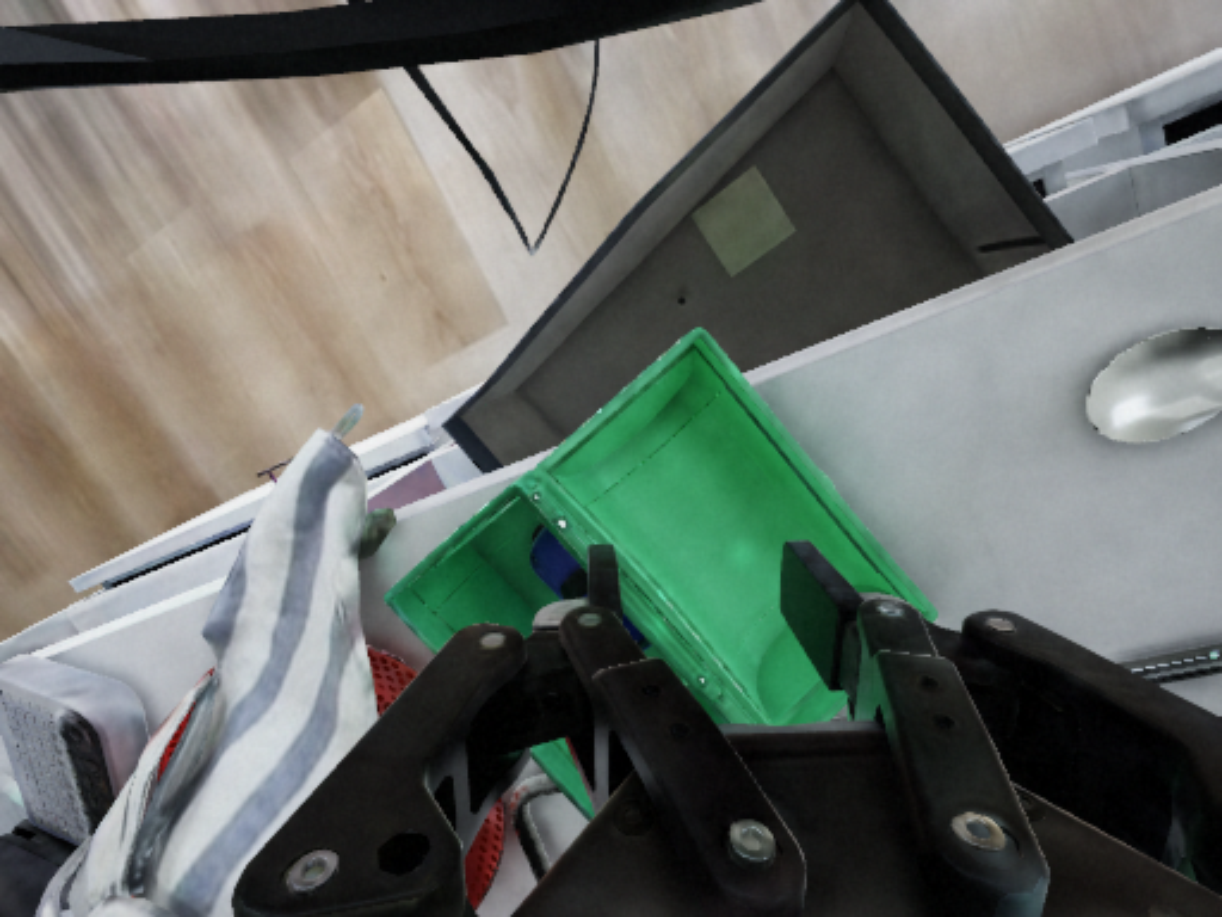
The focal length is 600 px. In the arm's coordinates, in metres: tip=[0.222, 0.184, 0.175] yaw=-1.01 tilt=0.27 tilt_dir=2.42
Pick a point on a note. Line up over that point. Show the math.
Note: pixel (733, 235)
Going straight down, the gripper lands at: (714, 470)
Offset right in the picture ~ -0.005 m, after correcting for the viewing angle (in raw pixels, the point is right of the landing spot)
Offset up in the picture ~ 0.092 m
Picture right, in the arm's axes = (cos(yaw), sin(yaw)) = (cos(-1.01), sin(-1.01)) = (0.532, -0.847)
Picture up, in the arm's axes = (-sin(yaw), cos(yaw)) = (0.847, 0.532)
Move = offset right * picture right + offset up * picture up = -0.005 * (0.532, -0.847) + 0.092 * (0.847, 0.532) = (0.075, 0.053) m
Goal = tip + move = (0.222, 0.184) + (0.075, 0.053) = (0.297, 0.237) m
Distance to move = sqrt(0.075**2 + 0.053**2) = 0.092 m
Lined up before the move (within 0.02 m)? 0.092 >= 0.02, so no
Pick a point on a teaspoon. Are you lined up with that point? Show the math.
Teaspoon: pixel (1168, 371)
Going straight down, the gripper lands at: (714, 470)
Offset right in the picture ~ 0.146 m
Offset up in the picture ~ 0.046 m
Picture right, in the arm's axes = (cos(yaw), sin(yaw)) = (cos(-1.01), sin(-1.01)) = (0.532, -0.847)
Picture up, in the arm's axes = (-sin(yaw), cos(yaw)) = (0.847, 0.532)
Move = offset right * picture right + offset up * picture up = 0.146 * (0.532, -0.847) + 0.046 * (0.847, 0.532) = (0.117, -0.099) m
Goal = tip + move = (0.222, 0.184) + (0.117, -0.099) = (0.339, 0.085) m
Distance to move = sqrt(0.117**2 + (-0.099)**2) = 0.153 m
Lined up (within 0.02 m)? 0.153 >= 0.02, so no
